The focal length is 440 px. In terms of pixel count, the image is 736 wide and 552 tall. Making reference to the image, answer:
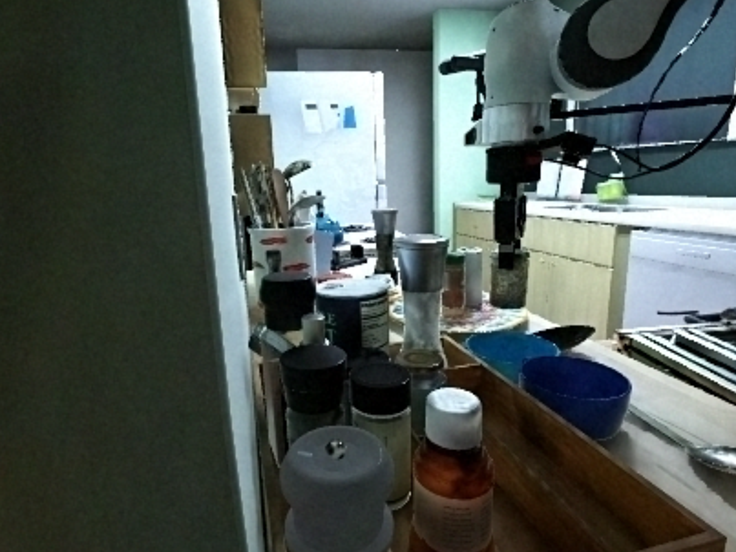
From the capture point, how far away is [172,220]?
0.13 meters

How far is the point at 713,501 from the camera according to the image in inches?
15.04

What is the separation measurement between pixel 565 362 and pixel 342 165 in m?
2.00

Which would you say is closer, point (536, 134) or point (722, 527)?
point (722, 527)

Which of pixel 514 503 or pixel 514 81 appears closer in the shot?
pixel 514 503

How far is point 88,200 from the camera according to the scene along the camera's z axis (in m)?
0.12

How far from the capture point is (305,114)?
7.418 feet

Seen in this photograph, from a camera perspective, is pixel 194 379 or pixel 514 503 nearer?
pixel 194 379

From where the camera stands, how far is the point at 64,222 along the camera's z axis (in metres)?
0.12

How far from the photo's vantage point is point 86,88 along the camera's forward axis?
0.12 m

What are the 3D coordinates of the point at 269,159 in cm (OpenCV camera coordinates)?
(-23.6, -27.3, 101.1)

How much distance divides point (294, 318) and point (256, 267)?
0.54m

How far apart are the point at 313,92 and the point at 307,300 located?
2123 mm

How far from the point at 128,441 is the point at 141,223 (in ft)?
0.23

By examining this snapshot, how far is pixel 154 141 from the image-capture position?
0.12m

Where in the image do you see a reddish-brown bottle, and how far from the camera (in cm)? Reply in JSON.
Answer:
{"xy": [446, 545], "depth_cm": 23.6}

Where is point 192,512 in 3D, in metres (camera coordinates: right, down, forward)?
(-0.062, 0.083, 0.150)

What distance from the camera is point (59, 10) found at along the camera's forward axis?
11.0 centimetres
